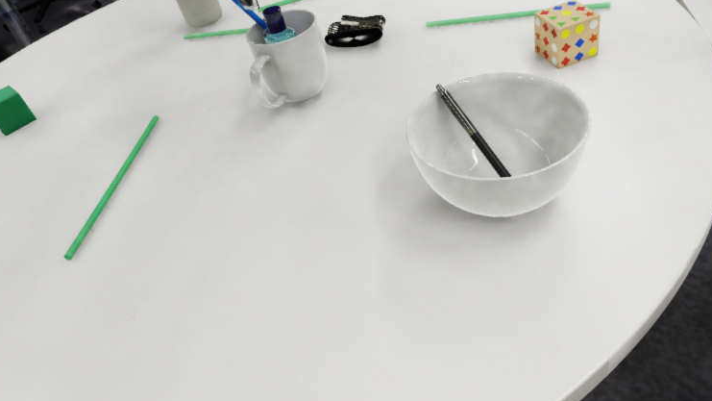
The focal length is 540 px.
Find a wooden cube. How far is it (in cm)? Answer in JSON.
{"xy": [560, 43], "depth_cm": 63.1}
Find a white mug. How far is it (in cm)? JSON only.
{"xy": [295, 69], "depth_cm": 66.7}
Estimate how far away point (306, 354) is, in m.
0.427
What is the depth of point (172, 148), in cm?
69.7
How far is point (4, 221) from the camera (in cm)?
65.0
